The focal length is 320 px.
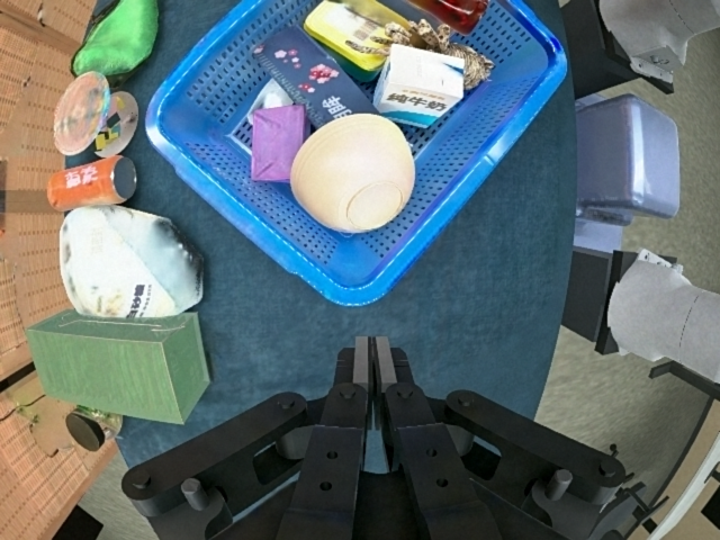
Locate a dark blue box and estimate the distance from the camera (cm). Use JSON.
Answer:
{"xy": [288, 45], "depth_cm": 24.5}

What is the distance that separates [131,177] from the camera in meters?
0.294

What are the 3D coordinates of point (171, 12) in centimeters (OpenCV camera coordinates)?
(-25.0, -34.1, 26.6)

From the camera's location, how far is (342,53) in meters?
0.258

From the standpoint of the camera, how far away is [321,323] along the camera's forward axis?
14.25 inches

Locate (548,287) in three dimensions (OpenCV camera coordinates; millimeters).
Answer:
(260, 24, 383)

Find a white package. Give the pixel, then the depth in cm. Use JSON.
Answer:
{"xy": [128, 275], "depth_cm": 29.4}

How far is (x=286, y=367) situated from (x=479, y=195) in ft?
1.028

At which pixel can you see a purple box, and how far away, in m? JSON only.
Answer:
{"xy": [268, 146], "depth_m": 0.256}

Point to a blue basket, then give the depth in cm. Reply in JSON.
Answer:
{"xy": [178, 138], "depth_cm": 22.3}

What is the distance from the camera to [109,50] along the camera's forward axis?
8.52 inches

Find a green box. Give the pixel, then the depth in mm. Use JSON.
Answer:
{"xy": [123, 375], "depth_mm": 254}

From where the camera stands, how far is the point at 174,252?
0.305 metres

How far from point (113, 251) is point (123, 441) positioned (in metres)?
0.345

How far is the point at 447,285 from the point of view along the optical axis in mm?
367

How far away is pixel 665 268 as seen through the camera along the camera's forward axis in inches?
12.36

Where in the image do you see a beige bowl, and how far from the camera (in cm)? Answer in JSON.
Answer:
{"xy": [336, 168], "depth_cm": 22.9}

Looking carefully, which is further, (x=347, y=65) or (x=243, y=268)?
(x=243, y=268)

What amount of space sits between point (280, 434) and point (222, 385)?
13.62 inches

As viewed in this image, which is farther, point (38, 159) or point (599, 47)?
point (38, 159)

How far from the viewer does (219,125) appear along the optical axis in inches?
11.50

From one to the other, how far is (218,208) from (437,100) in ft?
0.663

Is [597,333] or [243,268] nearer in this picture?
[243,268]
